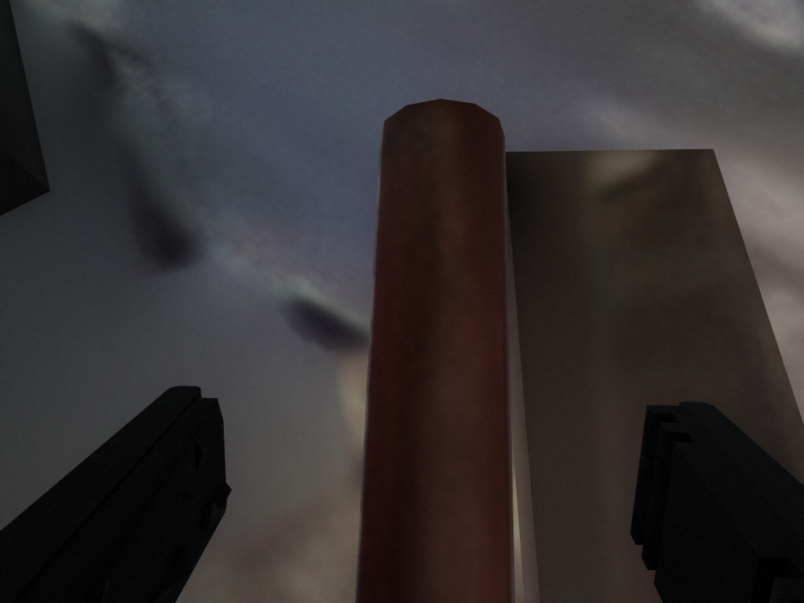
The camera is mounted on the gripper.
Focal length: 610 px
**In gripper-forward terms, how far away is pixel 473,351 from the tips, in centimetres? Number only.**
1.2

**Lateral offset, tool tip to pixel 378,372, in centimetres? Number only. Count right as positive.**
-0.7

**Could you estimate how far pixel 508,491 is from the fingertips of the gripper, in centimetres? Number only.**
1.4

